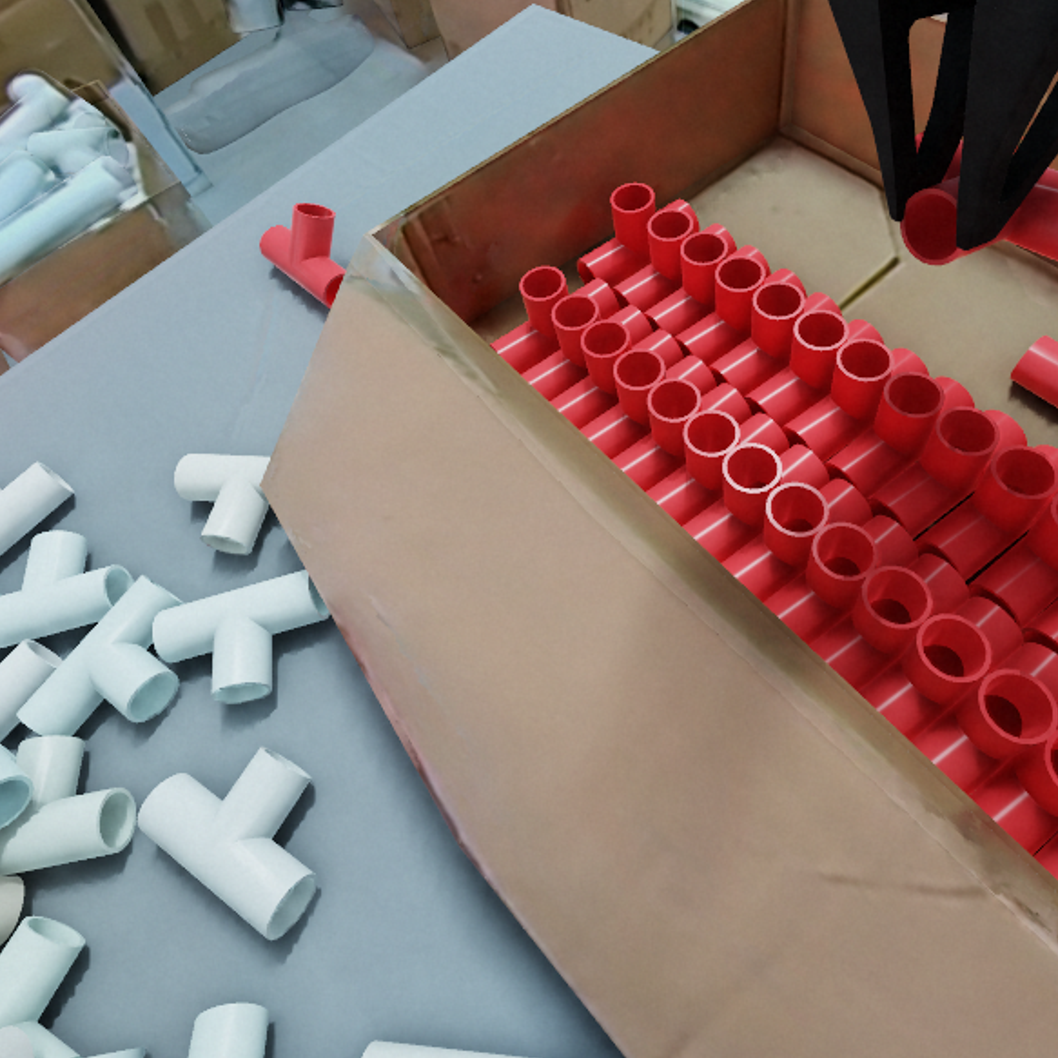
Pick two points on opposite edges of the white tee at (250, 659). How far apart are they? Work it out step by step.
Actual size ≈ 4.9 cm
Edge pixels: (231, 591), (261, 698)
Size in the image = √((261 - 231)² + (698 - 591)²) = 111 px
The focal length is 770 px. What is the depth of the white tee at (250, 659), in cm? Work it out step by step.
Distance from the camera = focal length × actual size / size in the image = 770 × 4.9 / 111 = 34.0 cm
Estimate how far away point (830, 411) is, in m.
0.343
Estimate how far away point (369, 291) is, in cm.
34.5
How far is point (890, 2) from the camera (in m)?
0.199
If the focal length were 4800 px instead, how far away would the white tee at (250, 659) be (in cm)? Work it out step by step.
Distance from the camera = focal length × actual size / size in the image = 4800 × 4.9 / 111 = 211.9 cm
